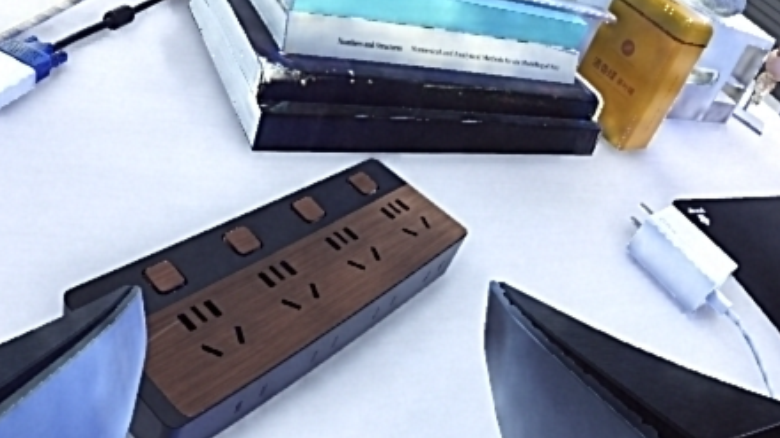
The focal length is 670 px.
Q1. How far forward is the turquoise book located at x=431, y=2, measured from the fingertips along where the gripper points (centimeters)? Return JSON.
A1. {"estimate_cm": 34.0}

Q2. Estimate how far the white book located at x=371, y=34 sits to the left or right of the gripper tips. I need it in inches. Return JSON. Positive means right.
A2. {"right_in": 1.1}

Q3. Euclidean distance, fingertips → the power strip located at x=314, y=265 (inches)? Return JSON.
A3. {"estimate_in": 7.1}

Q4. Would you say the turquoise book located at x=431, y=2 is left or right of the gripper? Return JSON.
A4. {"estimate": "right"}

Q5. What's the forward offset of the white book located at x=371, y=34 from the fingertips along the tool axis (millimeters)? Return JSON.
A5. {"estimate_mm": 325}

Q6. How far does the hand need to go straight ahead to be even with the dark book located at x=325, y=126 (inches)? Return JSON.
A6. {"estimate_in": 11.5}

